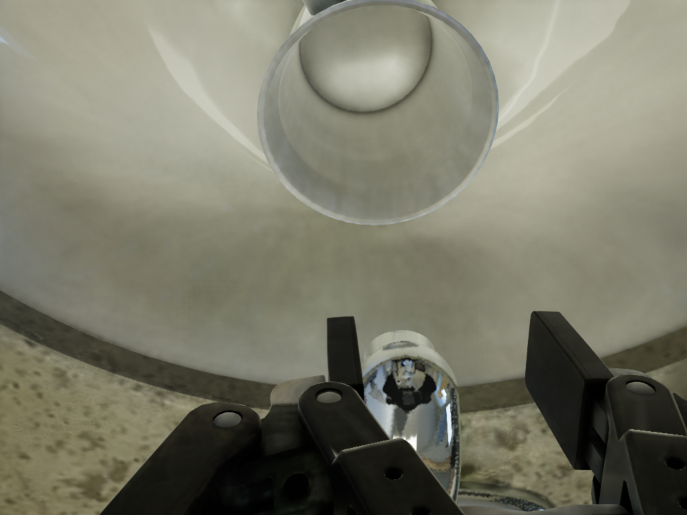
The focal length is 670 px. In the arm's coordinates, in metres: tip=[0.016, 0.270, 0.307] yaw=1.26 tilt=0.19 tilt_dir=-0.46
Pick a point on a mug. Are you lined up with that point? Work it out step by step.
Mug: pixel (398, 72)
Spot straight below the gripper: (381, 101)
Error right in the image ≈ 0.008 m
Error up in the image ≈ 0.016 m
Image right, in the arm's axes = (cos(yaw), sin(yaw)) = (cos(1.26), sin(1.26)) = (0.306, 0.952)
Image up, in the arm's axes = (-sin(yaw), cos(yaw)) = (-0.952, 0.306)
Move = error right · image right + error up · image up = 0.008 · (0.306, 0.952) + 0.016 · (-0.952, 0.306) = (-0.013, 0.013) m
Target = tip + move = (0.016, 0.270) + (-0.013, 0.013) = (0.003, 0.283) m
Length of the move = √((-0.013)² + 0.013²) = 0.018 m
Lined up (within 0.02 m)? 0.018 < 0.02, so yes
